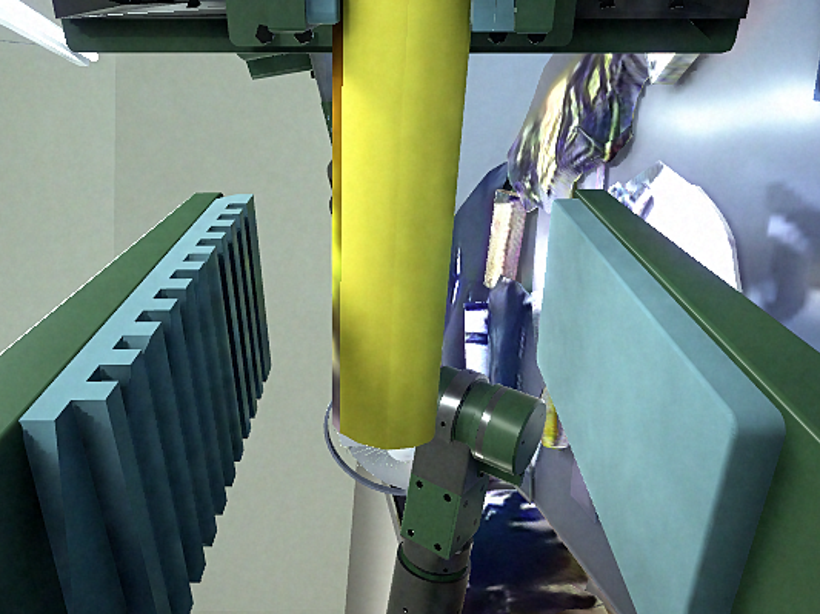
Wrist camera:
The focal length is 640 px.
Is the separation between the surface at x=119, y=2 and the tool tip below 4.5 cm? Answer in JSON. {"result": false}
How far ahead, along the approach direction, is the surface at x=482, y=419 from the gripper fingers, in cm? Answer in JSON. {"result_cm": 32.6}
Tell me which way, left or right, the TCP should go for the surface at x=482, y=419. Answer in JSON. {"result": "right"}
